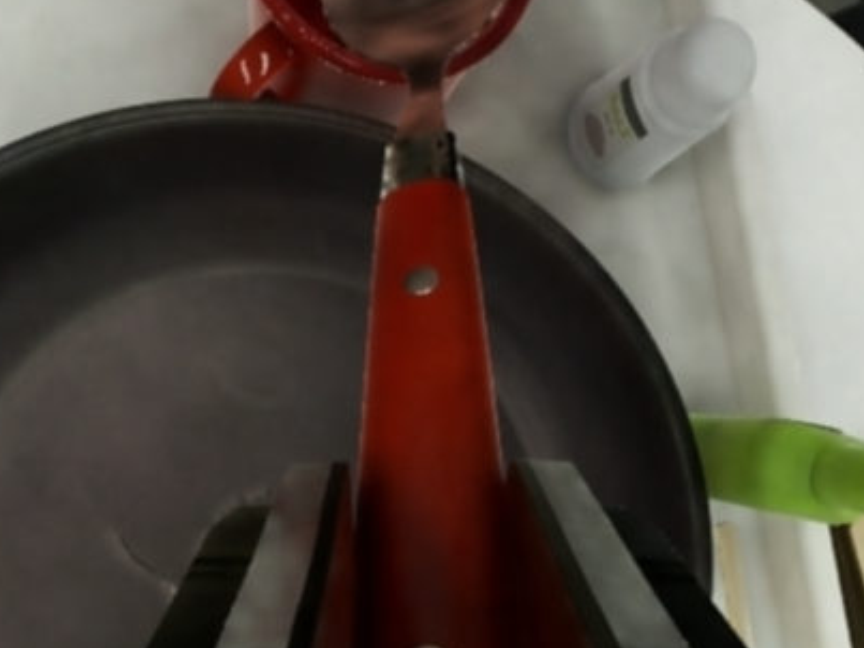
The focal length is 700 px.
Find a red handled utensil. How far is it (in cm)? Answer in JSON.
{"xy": [438, 447], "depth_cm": 8.0}
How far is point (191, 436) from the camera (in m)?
0.265
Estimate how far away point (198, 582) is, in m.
0.061
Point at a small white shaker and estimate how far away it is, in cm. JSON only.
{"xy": [693, 93], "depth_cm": 23.3}
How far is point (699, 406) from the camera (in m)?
0.312
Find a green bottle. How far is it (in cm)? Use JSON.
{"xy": [798, 464], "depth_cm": 22.2}
